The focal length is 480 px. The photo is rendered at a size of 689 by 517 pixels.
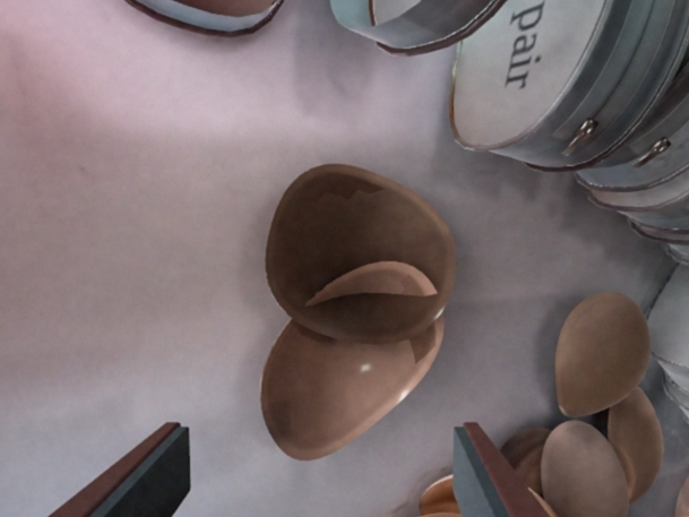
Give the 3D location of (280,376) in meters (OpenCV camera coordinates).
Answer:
(-0.036, 0.066, 0.269)

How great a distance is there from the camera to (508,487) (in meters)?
0.102

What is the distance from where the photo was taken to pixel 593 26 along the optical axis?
216 millimetres

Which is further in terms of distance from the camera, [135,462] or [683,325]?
[683,325]

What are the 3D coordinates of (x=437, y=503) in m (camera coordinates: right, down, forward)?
(0.074, 0.194, 0.373)

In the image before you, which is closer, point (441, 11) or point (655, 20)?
point (441, 11)

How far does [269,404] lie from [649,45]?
0.262 meters

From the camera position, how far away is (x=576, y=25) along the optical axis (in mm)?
224

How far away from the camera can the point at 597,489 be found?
14.72 inches

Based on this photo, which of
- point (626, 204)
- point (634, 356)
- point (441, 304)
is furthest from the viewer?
point (634, 356)

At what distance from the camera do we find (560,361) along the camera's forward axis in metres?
0.371

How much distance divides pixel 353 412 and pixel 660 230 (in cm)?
27.0

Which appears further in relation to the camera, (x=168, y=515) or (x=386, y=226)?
(x=386, y=226)

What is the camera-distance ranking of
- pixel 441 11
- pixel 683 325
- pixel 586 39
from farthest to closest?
pixel 683 325
pixel 586 39
pixel 441 11

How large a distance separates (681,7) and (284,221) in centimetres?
22.2

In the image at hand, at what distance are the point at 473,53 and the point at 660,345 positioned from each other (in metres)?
0.314

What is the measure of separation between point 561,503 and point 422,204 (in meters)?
0.271

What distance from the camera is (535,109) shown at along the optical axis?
0.790 ft

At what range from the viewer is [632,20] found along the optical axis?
0.220 m

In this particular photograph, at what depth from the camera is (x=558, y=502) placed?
373 mm

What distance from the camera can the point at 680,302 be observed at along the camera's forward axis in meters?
0.428

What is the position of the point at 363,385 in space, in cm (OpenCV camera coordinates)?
(1.3, 8.3, 31.3)

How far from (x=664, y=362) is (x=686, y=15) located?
0.963ft
